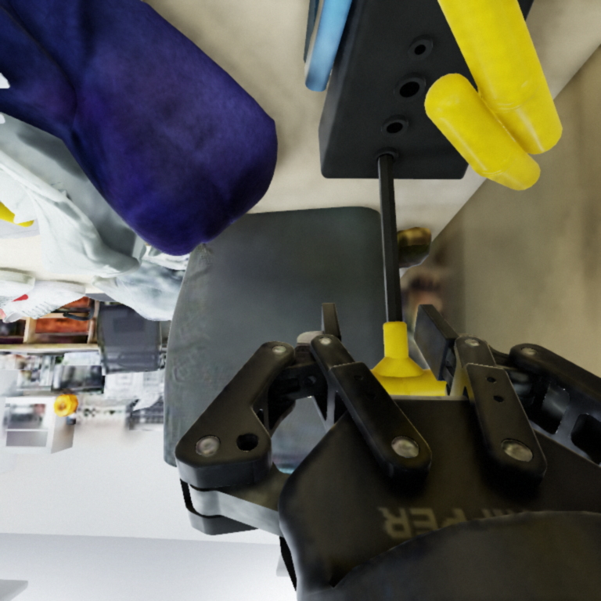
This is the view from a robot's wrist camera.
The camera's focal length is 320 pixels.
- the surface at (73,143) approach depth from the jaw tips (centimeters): 3
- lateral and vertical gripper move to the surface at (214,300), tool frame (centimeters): 15 to the left and 7 down
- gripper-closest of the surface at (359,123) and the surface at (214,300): surface at (359,123)
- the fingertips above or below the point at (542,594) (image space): above
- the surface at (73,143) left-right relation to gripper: left
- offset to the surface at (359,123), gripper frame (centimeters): 1 to the left, 10 up and 7 forward
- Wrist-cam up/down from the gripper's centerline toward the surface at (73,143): up
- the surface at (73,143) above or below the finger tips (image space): above
